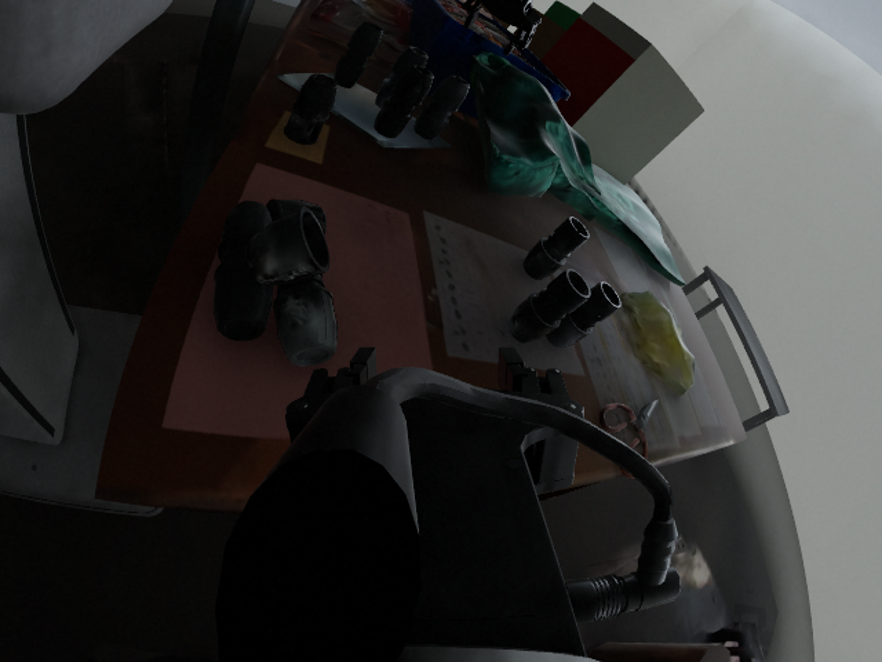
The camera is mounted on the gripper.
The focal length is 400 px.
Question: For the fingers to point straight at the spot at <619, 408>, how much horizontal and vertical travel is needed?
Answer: right 24.1 centimeters and down 16.7 centimeters

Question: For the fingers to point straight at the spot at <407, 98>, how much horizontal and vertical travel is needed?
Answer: left 4.3 centimeters and up 23.6 centimeters

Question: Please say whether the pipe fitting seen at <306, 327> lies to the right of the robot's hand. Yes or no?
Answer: no

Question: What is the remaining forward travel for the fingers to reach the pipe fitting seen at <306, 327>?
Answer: 8.0 centimeters

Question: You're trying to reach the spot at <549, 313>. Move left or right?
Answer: right

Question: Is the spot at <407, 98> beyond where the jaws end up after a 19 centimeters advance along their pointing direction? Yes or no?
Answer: yes

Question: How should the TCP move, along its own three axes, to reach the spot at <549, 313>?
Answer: right 11.4 centimeters, down 2.6 centimeters and forward 22.3 centimeters

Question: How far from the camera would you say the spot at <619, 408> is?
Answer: 48.7 centimeters

